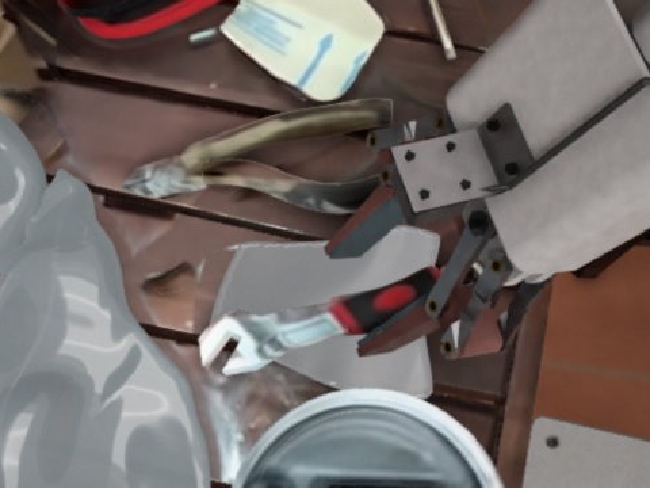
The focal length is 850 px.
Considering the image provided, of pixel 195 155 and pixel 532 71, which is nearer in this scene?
pixel 532 71

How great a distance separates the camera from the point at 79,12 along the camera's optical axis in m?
0.489

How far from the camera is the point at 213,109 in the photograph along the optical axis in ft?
1.648

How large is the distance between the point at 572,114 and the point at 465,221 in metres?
0.074

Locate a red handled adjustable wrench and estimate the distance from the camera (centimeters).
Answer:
(327, 319), 43.9 centimeters

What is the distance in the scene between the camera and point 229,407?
0.440m

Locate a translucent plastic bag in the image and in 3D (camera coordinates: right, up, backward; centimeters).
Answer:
(31, 382), at (-13.9, -6.6, -40.2)

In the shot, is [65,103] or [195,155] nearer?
[195,155]

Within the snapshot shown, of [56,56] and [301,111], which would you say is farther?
[56,56]

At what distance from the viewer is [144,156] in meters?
0.492

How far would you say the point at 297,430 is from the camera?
0.274m

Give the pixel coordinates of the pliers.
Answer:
[199, 159]

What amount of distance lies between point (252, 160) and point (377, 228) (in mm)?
112

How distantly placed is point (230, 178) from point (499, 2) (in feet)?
0.662

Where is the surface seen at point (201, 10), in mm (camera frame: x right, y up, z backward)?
(-76, 144, -522)

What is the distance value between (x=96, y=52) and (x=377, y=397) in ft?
1.107

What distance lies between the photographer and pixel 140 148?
0.494 meters

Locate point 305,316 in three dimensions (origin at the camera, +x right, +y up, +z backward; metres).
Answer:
(-0.010, -0.037, -0.439)

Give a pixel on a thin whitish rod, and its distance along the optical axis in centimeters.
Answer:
(438,14), 51.4 centimeters

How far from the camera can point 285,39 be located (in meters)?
0.508

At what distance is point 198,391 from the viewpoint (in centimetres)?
44.3
